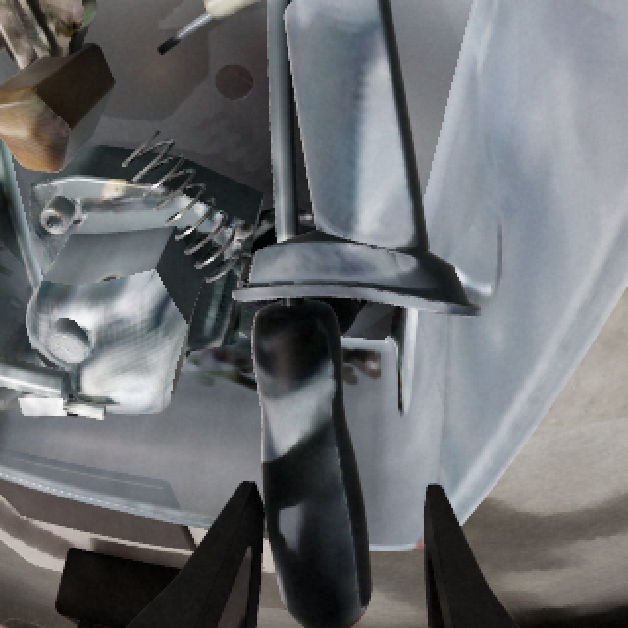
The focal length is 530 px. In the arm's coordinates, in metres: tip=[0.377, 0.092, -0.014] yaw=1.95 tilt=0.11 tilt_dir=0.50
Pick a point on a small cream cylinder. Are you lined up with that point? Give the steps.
Small cream cylinder: at (218, 2)
Going straight down, the gripper lands at: (343, 442)
Error right in the image ≈ -0.024 m
Error up in the image ≈ 0.094 m
Image right, in the arm's axes = (cos(yaw), sin(yaw)) = (cos(1.95), sin(1.95)) = (-0.370, 0.929)
Image up, in the arm's axes = (-sin(yaw), cos(yaw)) = (-0.929, -0.370)
Move = error right × image right + error up × image up = -0.024 × (-0.370, 0.929) + 0.094 × (-0.929, -0.370) = (-0.078, -0.057) m
New position = tip + move = (0.377, 0.092) + (-0.078, -0.057) = (0.299, 0.035) m
Distance to move = √((-0.078)² + (-0.057)²) = 0.097 m
Lined up (within 0.02 m)? 0.097 ≥ 0.02, so no
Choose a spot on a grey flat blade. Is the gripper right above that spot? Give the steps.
Grey flat blade: at (366, 138)
Going straight down, the gripper lands at: (343, 442)
Error right in the image ≈ 0.008 m
Error up in the image ≈ 0.073 m
Image right, in the arm's axes = (cos(yaw), sin(yaw)) = (cos(1.95), sin(1.95)) = (-0.370, 0.929)
Image up, in the arm's axes = (-sin(yaw), cos(yaw)) = (-0.929, -0.370)
Move = error right × image right + error up × image up = 0.008 × (-0.370, 0.929) + 0.073 × (-0.929, -0.370) = (-0.071, -0.020) m
New position = tip + move = (0.377, 0.092) + (-0.071, -0.020) = (0.306, 0.072) m
Distance to move = √((-0.071)² + (-0.020)²) = 0.074 m
Lined up (within 0.02 m)? 0.074 ≥ 0.02, so no
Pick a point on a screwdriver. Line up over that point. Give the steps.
Screwdriver: at (311, 393)
Going straight down, the gripper lands at: (343, 442)
Error right in the image ≈ -0.004 m
Error up in the image ≈ 0.027 m
Image right, in the arm's axes = (cos(yaw), sin(yaw)) = (cos(1.95), sin(1.95)) = (-0.370, 0.929)
Image up, in the arm's axes = (-sin(yaw), cos(yaw)) = (-0.929, -0.370)
Move = error right × image right + error up × image up = -0.004 × (-0.370, 0.929) + 0.027 × (-0.929, -0.370) = (-0.024, -0.014) m
New position = tip + move = (0.377, 0.092) + (-0.024, -0.014) = (0.353, 0.078) m
Distance to move = √((-0.024)² + (-0.014)²) = 0.028 m
Lined up already (within 0.02 m)? 0.028 ≥ 0.02, so no
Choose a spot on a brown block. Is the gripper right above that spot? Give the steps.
Brown block: at (61, 106)
Going straight down, the gripper lands at: (343, 442)
Error right in the image ≈ -0.053 m
Error up in the image ≈ 0.083 m
Image right, in the arm's axes = (cos(yaw), sin(yaw)) = (cos(1.95), sin(1.95)) = (-0.370, 0.929)
Image up, in the arm's axes = (-sin(yaw), cos(yaw)) = (-0.929, -0.370)
Move = error right × image right + error up × image up = -0.053 × (-0.370, 0.929) + 0.083 × (-0.929, -0.370) = (-0.057, -0.080) m
New position = tip + move = (0.377, 0.092) + (-0.057, -0.080) = (0.320, 0.012) m
Distance to move = √((-0.057)² + (-0.080)²) = 0.098 m
Lined up (within 0.02 m)? 0.098 ≥ 0.02, so no
